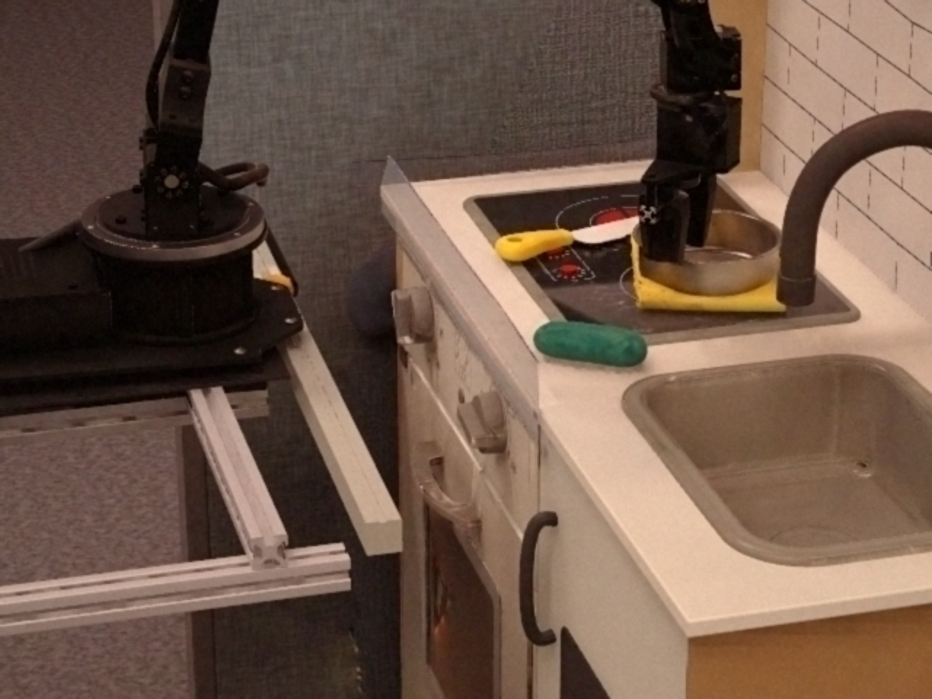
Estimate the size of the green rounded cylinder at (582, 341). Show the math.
True size ≈ 7.3 cm
Edges: (533, 335), (648, 351)
Size in the image = √((648 - 533)² + (351 - 335)²) = 116 px
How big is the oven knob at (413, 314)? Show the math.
True size ≈ 3.9 cm
Edges: (410, 288), (417, 343)
Size in the image = √((417 - 410)² + (343 - 288)²) = 55 px
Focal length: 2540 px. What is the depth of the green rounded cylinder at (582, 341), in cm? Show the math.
Depth = focal length × true size / size in the image = 2540 × 7.3 / 116 = 159.8 cm
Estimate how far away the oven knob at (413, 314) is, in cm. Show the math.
Depth = focal length × true size / size in the image = 2540 × 3.9 / 55 = 180.1 cm
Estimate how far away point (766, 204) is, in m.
1.824
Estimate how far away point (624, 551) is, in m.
1.403
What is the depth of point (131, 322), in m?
1.550
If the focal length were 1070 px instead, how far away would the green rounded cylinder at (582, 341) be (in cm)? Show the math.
Depth = focal length × true size / size in the image = 1070 × 7.3 / 116 = 67.3 cm
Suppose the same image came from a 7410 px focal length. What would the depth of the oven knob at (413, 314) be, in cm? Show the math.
Depth = focal length × true size / size in the image = 7410 × 3.9 / 55 = 525.4 cm
